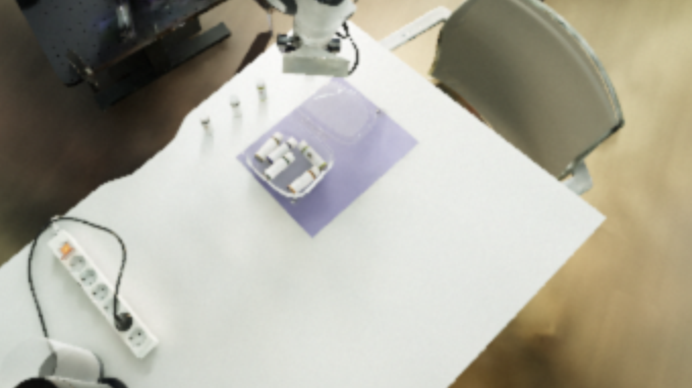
Between the white power strip @ (92,283) and the surface at (389,41), what's closest to the camera?
the white power strip @ (92,283)
Find the distance between the clear plastic container @ (328,116) and the camera. Use metres. Roughly is fine.
1.3 meters
For my depth test, please say which of the surface at (190,198) and the surface at (678,317) is the farther object.
the surface at (678,317)
